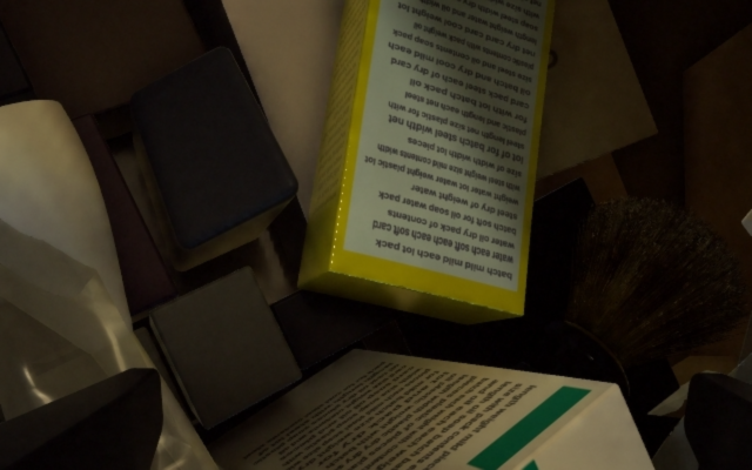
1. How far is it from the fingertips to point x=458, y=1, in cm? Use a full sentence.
The Euclidean distance from the gripper fingertips to point x=458, y=1 is 9.1 centimetres.
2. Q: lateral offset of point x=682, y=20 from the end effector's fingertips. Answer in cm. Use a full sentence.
Taken left-right from the claw, point x=682, y=20 is located 9.9 centimetres to the right.
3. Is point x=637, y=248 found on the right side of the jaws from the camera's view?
Yep.
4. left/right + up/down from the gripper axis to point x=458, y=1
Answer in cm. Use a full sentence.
Aligning the claw with point x=458, y=1 in gripper coordinates takes 1.1 centimetres to the right and 6.4 centimetres up.
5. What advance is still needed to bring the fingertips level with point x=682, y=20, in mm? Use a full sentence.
Along the tool axis, point x=682, y=20 sits beyond the tool tip by 150 millimetres.
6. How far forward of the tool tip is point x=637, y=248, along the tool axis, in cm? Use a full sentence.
Point x=637, y=248 lies ahead of the gripper tips, along the gripper axis, by 6.7 centimetres.
